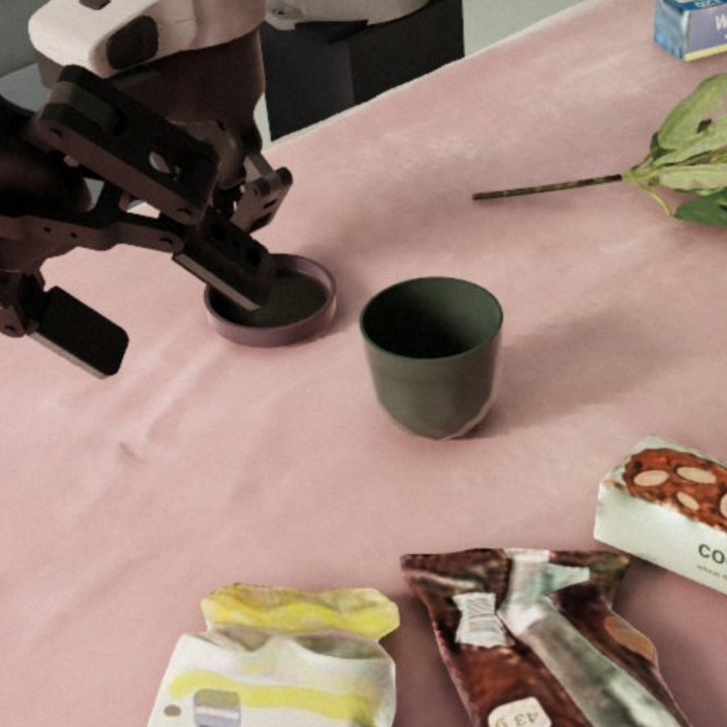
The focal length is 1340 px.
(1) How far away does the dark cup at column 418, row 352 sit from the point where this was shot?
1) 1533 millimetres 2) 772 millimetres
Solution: 2)
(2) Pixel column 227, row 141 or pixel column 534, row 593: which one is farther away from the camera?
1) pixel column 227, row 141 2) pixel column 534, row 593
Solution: 1)
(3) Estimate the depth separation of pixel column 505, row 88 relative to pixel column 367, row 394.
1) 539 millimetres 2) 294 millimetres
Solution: 2)
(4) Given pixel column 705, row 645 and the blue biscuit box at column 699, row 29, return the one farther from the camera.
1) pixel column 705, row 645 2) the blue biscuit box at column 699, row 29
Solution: 2)
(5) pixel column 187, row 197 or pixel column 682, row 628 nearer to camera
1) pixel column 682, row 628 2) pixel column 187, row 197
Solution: 2)
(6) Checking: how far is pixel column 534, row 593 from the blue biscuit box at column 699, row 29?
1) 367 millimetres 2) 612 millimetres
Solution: 2)
